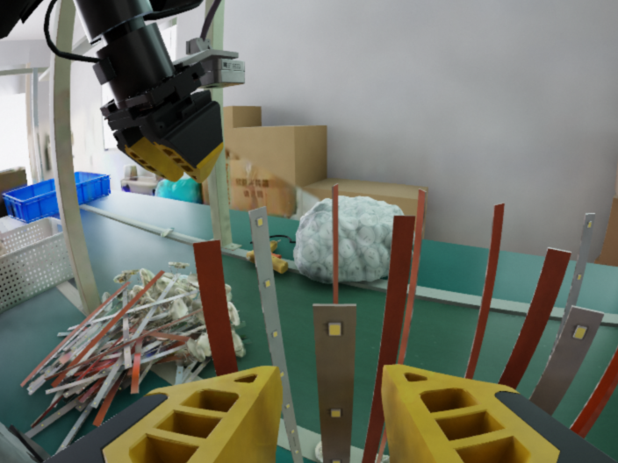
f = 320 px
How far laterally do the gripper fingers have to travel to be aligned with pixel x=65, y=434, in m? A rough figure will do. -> Left: 0.34 m
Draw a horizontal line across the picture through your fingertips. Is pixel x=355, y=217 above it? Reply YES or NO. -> YES
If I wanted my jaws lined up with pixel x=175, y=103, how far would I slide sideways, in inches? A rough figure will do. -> Left: 5 in
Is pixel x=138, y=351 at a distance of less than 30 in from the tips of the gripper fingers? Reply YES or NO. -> YES
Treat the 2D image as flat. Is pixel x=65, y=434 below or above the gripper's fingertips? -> Below
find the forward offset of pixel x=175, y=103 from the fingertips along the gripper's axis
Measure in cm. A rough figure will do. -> Around 15 cm
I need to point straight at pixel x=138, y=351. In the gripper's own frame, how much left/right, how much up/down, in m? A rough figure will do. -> Left: 0.28 m; down: 0.22 m
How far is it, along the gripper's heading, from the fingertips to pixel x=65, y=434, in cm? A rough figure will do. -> Around 8 cm
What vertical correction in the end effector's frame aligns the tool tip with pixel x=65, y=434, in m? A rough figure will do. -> Down: 0.27 m
